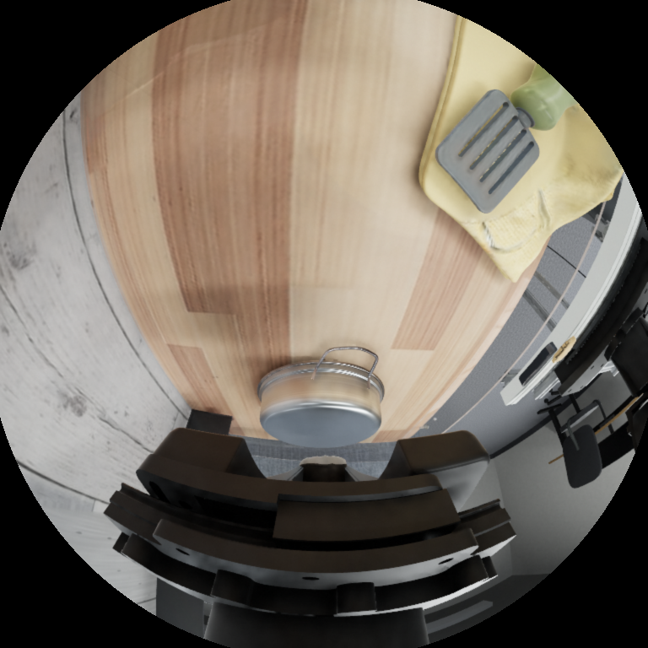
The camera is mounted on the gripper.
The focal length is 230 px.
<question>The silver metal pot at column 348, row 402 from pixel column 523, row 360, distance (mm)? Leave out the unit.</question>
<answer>1689</answer>
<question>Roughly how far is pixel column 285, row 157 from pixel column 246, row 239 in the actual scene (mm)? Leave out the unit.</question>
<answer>38</answer>
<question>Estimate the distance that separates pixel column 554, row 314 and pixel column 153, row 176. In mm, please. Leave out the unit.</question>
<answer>1624</answer>
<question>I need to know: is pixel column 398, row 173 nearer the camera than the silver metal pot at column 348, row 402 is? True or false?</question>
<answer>true</answer>
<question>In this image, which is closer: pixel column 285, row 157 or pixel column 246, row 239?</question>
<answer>pixel column 285, row 157</answer>
